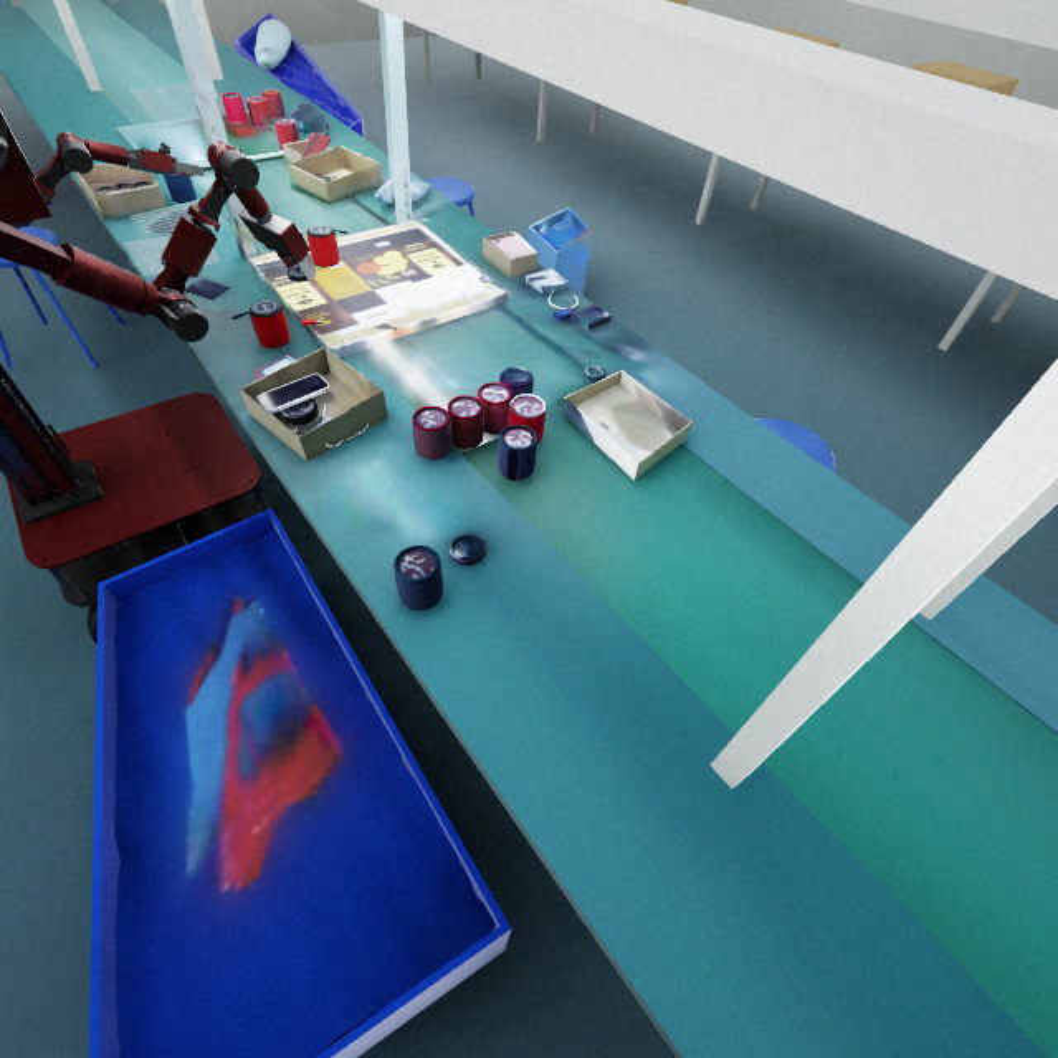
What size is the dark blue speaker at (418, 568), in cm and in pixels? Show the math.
Real span ≈ 10.6 cm
Edges: (418, 545), (418, 610)
Span in pixels = 610 - 545 = 65 px
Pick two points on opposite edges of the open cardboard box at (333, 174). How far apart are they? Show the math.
Real span ≈ 29.5 cm
Edges: (293, 190), (372, 160)
Span in pixels = sqrt((372 - 293)^2 + (190 - 160)^2) = 85 px
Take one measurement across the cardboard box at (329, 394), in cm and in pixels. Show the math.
Real span ≈ 23.3 cm
Edges: (267, 429), (364, 375)
Span in pixels = sqrt((364 - 267)^2 + (429 - 375)^2) = 111 px
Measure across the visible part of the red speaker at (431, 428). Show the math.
Real span ≈ 11.0 cm
Edges: (431, 406), (431, 461)
Span in pixels = 461 - 406 = 55 px
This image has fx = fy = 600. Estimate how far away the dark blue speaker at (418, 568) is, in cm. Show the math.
Depth = focal length * real span / span in pixels = 600 * 10.6 / 65 = 97.8 cm
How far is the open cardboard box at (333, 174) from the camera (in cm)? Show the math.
Depth = focal length * real span / span in pixels = 600 * 29.5 / 85 = 208.2 cm
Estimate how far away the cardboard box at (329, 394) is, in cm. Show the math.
Depth = focal length * real span / span in pixels = 600 * 23.3 / 111 = 125.9 cm
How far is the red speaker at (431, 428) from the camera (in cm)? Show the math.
Depth = focal length * real span / span in pixels = 600 * 11.0 / 55 = 120.0 cm
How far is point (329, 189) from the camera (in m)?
1.98
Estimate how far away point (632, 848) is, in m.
0.79
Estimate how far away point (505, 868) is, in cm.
142.5
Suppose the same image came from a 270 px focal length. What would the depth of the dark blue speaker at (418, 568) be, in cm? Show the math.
Depth = focal length * real span / span in pixels = 270 * 10.6 / 65 = 44.0 cm
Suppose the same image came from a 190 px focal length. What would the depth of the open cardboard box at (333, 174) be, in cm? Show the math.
Depth = focal length * real span / span in pixels = 190 * 29.5 / 85 = 65.9 cm
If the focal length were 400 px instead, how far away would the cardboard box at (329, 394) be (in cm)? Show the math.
Depth = focal length * real span / span in pixels = 400 * 23.3 / 111 = 84.0 cm
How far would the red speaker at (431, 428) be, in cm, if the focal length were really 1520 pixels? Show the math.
Depth = focal length * real span / span in pixels = 1520 * 11.0 / 55 = 304.0 cm
